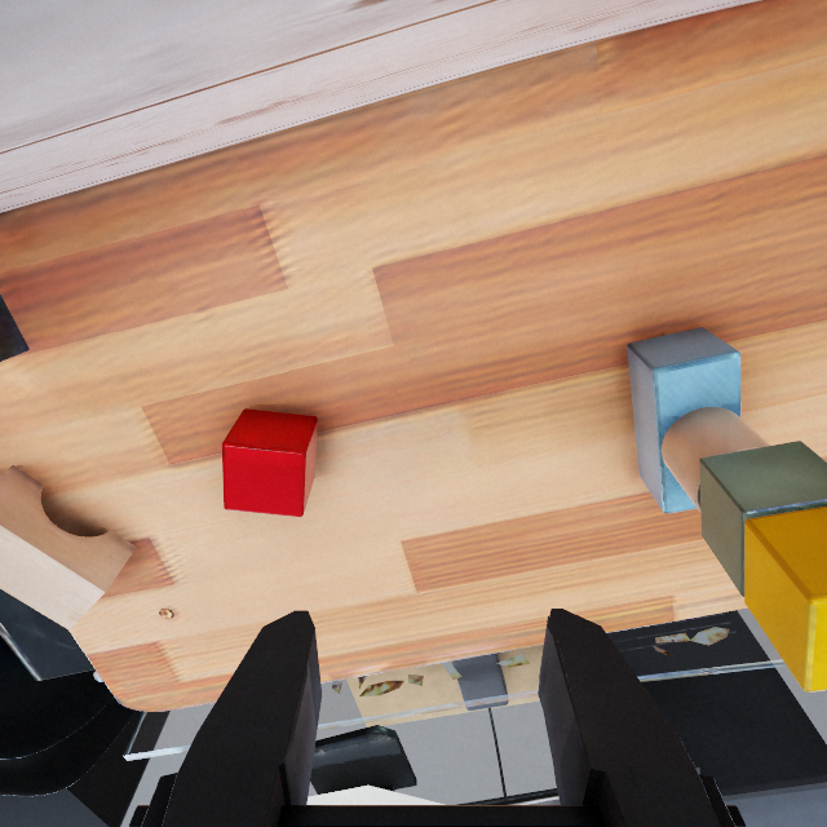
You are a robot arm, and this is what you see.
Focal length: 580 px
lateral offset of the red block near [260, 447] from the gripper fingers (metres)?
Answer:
0.058 to the left
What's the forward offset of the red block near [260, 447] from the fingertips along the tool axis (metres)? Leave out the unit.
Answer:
0.084
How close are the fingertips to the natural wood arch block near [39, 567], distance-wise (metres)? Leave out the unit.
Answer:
0.182
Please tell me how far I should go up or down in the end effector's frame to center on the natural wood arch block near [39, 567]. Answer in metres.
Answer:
0.052 down
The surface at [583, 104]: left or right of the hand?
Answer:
right
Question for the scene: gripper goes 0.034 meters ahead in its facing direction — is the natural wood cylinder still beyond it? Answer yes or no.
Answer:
Yes.
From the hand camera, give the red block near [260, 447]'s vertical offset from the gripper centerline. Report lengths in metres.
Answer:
0.004 up
